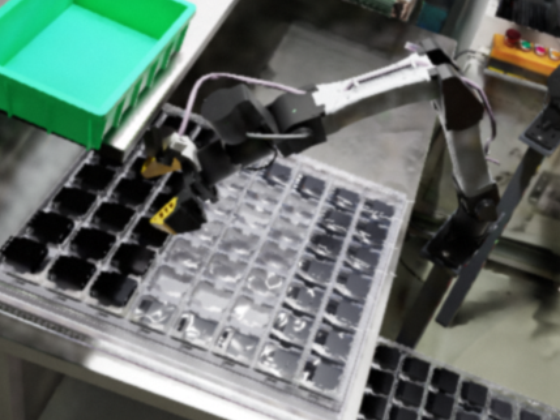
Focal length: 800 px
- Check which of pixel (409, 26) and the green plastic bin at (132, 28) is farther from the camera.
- Pixel (409, 26).
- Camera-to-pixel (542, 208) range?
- 233.6cm.
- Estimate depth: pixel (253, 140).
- 114.6cm.
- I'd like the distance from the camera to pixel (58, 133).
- 89.9cm.
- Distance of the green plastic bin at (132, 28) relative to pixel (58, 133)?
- 21.1cm.
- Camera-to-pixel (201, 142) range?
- 140.4cm.
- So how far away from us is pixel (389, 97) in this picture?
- 113.7cm.
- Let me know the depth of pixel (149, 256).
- 122.3cm.
